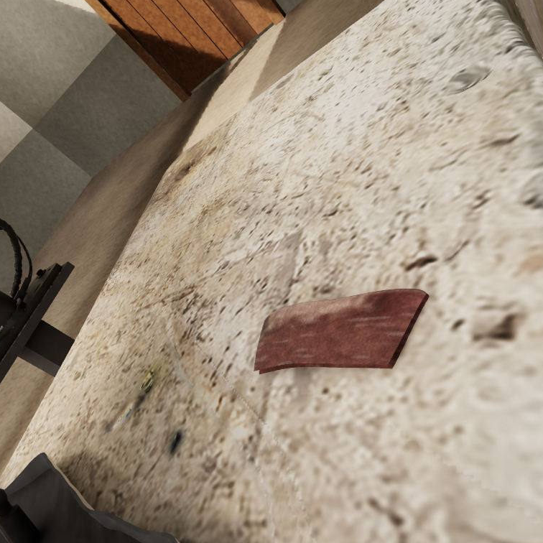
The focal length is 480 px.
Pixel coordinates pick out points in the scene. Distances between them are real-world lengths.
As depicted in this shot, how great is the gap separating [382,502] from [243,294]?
0.158 metres

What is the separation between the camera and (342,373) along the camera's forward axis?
0.629 ft

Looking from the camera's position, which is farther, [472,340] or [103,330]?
[103,330]

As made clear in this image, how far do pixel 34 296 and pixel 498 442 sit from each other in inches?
24.20

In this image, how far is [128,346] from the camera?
0.353m

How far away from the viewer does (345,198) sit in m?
0.274

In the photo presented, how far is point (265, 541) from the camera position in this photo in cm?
16.7

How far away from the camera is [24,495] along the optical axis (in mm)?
310

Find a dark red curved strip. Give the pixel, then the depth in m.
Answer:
(377, 328), 0.186 m

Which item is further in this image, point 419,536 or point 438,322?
point 438,322

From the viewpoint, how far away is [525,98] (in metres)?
0.221

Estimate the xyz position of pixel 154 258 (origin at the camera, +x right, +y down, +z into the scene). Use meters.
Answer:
(-0.108, -0.012, 0.437)

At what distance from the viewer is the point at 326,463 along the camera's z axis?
0.557ft

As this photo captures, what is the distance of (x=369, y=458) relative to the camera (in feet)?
0.523

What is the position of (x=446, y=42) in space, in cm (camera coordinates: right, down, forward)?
(11.3, -14.8, 30.9)

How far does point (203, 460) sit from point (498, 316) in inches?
5.50

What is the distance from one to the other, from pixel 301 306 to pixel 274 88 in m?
0.365

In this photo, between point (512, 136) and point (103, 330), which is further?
point (103, 330)
